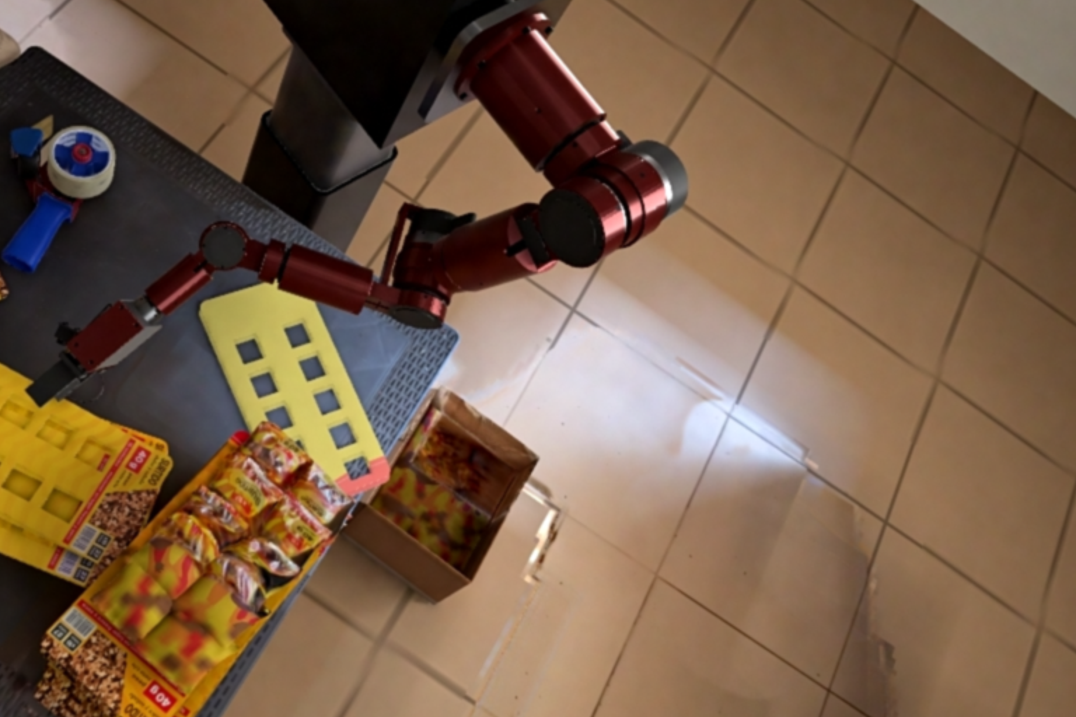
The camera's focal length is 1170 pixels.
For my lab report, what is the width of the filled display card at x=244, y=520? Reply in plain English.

Probably around 17 centimetres.

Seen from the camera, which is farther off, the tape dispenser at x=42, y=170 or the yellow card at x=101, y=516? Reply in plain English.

The tape dispenser sits farther back.

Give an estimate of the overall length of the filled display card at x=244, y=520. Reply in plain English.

I'd guess 36 centimetres.

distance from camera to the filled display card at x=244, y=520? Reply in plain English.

137 centimetres from the camera.

